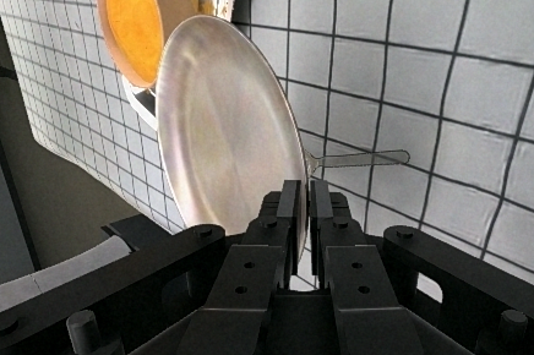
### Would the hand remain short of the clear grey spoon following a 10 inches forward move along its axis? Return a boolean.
False

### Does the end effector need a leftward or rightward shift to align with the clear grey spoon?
Right.

